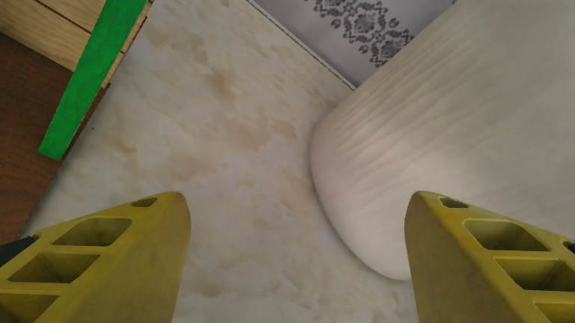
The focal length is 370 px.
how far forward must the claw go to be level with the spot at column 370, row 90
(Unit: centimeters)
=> ~24.8 cm
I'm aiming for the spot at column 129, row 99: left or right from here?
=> Left
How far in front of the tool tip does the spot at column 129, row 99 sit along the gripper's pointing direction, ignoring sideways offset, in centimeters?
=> ~17.3 cm
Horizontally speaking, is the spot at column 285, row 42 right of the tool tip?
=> No
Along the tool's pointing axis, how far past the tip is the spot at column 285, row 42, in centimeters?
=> ~41.0 cm
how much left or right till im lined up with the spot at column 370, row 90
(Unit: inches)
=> Right by 2.6 in
